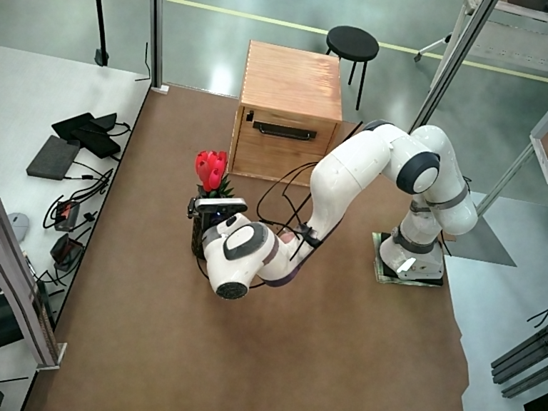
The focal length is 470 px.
depth of point (x=457, y=364)
In m, please. Tell me briefly.
About 1.42 m.
depth of the grey flat box at (x=58, y=156)
In m, please. Tell me briefly.
About 1.59 m.
depth of the red tulip bouquet at (x=212, y=179)
In m, please. Tell me briefly.
About 1.21 m.
depth of point (x=486, y=203)
In m, please. Tell me briefly.
About 2.62 m.
depth of point (x=212, y=196)
In m, please. Tell me briefly.
About 1.28 m.
depth of point (x=267, y=355)
In m, please. Tell me briefly.
About 1.33 m.
How far is point (x=486, y=203) away from the red tulip bouquet at (x=212, y=179) in m? Answer in a sentence.
That's roughly 1.94 m.
What distance separates point (x=227, y=357) from the camera in m? Answer in a sentence.
I'd estimate 1.30 m.
